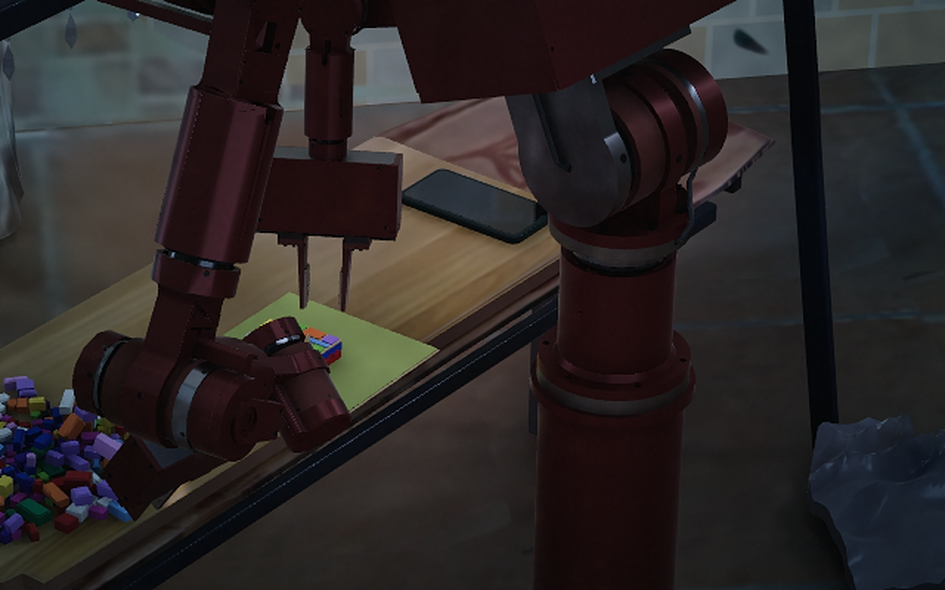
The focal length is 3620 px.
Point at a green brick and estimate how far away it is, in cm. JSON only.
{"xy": [34, 514], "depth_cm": 336.3}
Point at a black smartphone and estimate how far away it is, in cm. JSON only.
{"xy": [482, 210], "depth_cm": 389.8}
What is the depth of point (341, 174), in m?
3.454
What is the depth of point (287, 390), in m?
2.997
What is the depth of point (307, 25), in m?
3.426
